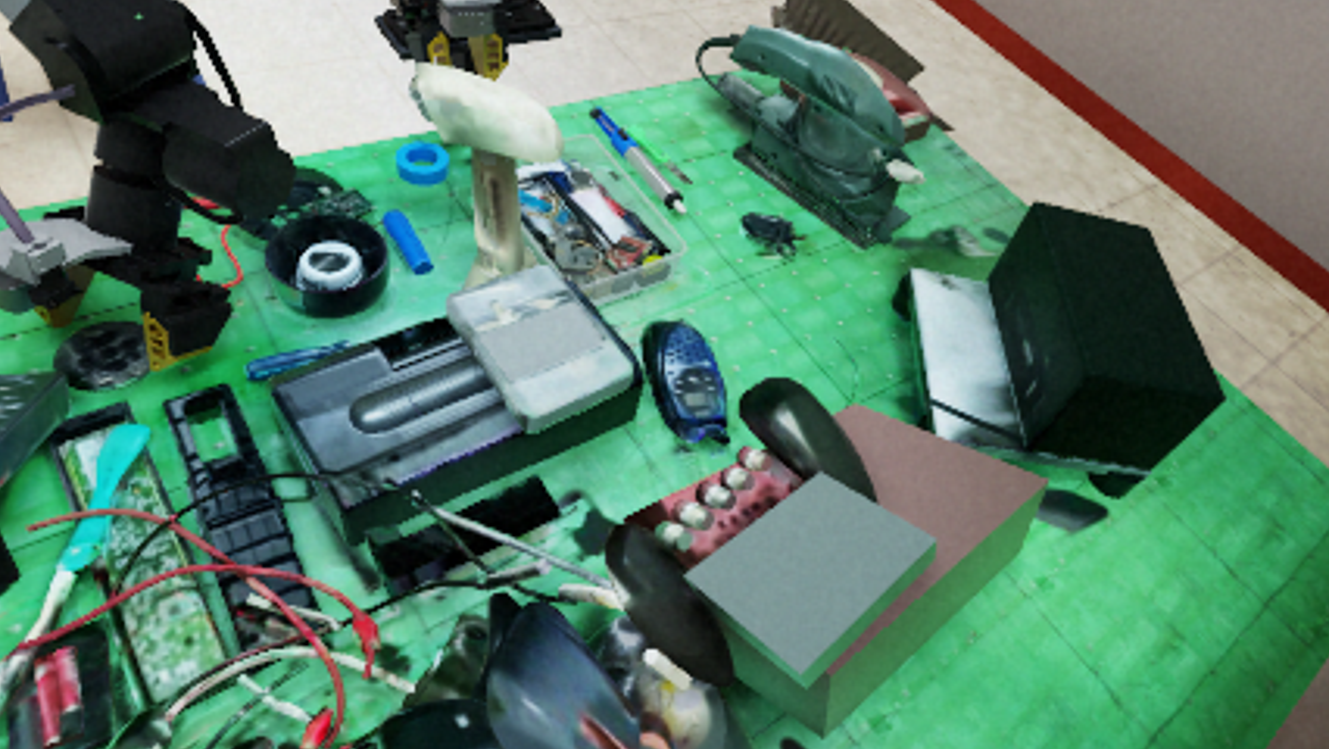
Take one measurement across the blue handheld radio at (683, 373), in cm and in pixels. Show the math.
Real size ≈ 11.7 cm
Endpoints: (668, 321), (702, 436)
Size in the image = √((702 − 668)² + (436 − 321)²) = 120 px
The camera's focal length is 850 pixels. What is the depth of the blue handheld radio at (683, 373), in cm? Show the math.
Depth = focal length × real size ÷ size in the image = 850 × 11.7 ÷ 120 = 82.9 cm
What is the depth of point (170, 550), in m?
0.59
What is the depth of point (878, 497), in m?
0.60
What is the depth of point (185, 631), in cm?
55.9
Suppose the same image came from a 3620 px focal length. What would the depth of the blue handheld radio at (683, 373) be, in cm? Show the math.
Depth = focal length × real size ÷ size in the image = 3620 × 11.7 ÷ 120 = 352.9 cm
